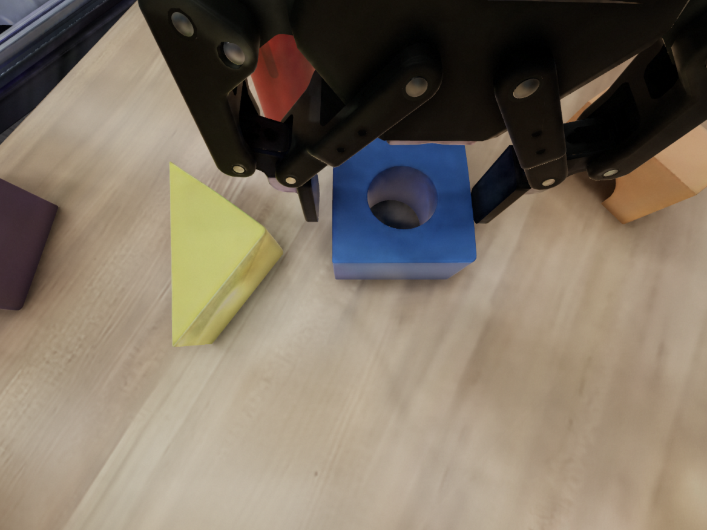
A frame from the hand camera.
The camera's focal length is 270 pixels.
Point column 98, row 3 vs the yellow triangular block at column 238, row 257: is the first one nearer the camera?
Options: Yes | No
No
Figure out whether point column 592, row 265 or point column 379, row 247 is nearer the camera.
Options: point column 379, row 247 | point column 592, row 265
point column 379, row 247
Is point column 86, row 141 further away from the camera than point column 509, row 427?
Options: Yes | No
Yes
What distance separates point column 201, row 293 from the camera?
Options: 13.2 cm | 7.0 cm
13.2 cm
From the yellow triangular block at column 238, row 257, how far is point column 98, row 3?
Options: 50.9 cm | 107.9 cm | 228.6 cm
50.9 cm
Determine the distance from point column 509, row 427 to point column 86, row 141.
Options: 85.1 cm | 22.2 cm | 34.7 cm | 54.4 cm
34.7 cm
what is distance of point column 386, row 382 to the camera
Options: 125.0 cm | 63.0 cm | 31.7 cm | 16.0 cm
16.0 cm
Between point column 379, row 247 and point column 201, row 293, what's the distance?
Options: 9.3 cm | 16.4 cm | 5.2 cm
9.3 cm
